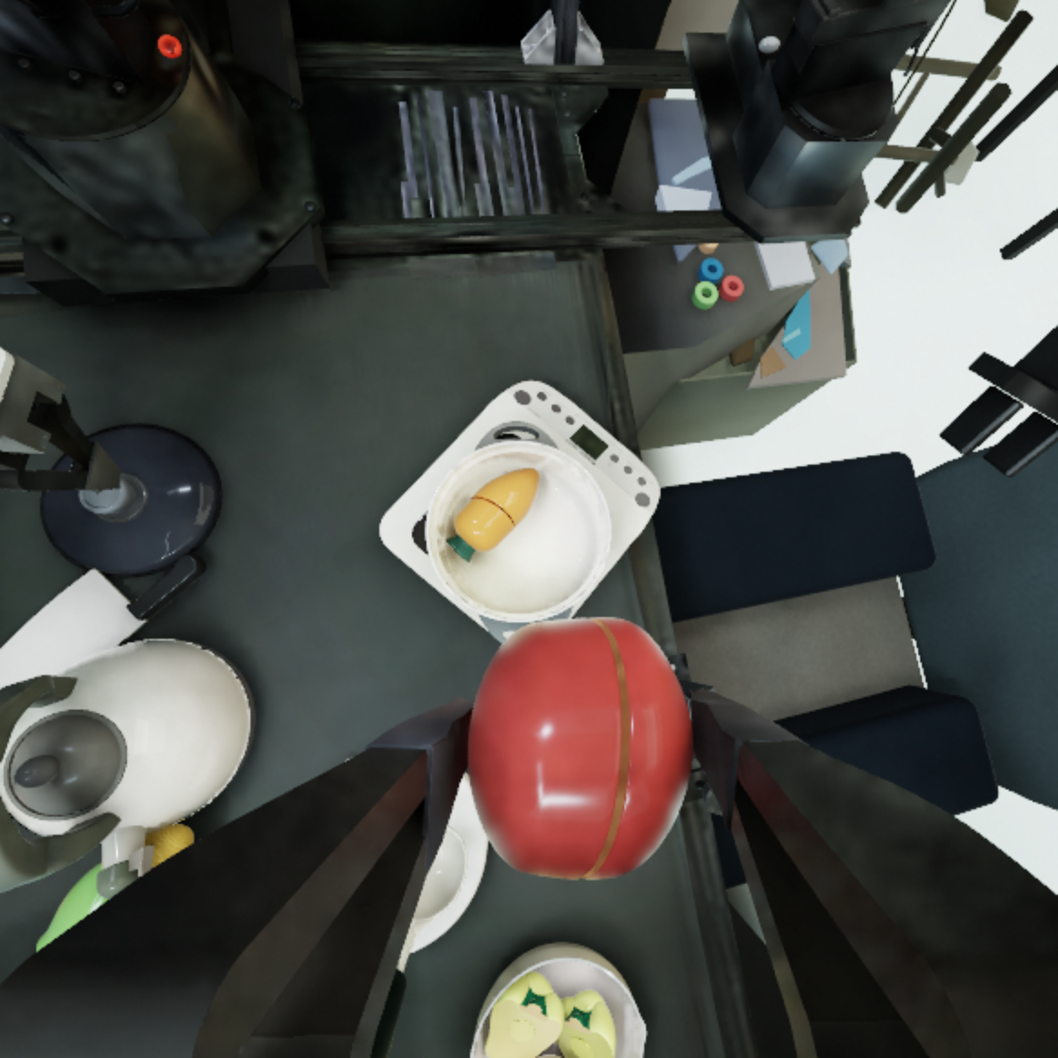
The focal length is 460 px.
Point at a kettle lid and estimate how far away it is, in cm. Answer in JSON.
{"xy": [46, 784], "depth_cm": 24.6}
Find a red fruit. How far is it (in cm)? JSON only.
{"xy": [665, 737], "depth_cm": 8.8}
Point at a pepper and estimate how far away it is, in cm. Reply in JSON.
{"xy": [596, 1049], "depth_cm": 31.2}
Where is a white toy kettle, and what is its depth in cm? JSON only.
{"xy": [160, 683], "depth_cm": 28.6}
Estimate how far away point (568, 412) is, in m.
0.376
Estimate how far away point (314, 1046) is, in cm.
6.6
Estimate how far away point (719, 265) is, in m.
0.696
